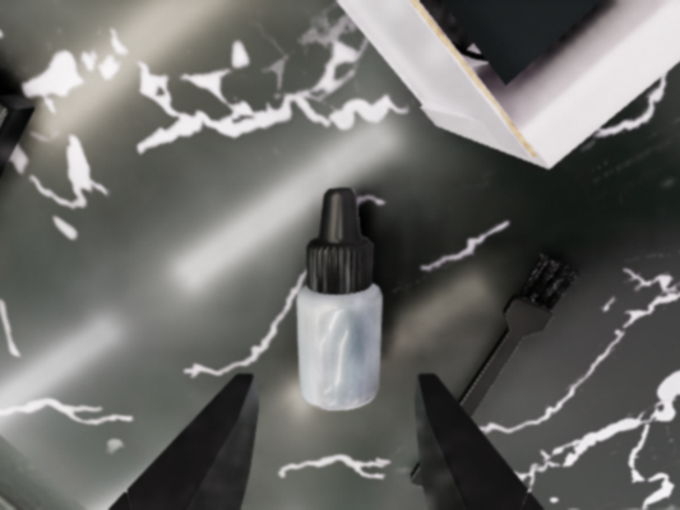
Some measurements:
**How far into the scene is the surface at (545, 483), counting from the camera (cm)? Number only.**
14

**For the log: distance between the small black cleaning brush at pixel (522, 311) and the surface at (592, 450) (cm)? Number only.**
6

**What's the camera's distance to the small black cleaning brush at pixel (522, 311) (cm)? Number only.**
12

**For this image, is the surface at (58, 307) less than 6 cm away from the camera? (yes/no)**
No

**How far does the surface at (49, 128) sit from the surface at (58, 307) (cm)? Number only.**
5

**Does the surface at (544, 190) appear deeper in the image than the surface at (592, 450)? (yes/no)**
No

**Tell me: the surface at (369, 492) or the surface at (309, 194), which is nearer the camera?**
surface at (309, 194)

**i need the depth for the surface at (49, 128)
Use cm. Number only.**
11

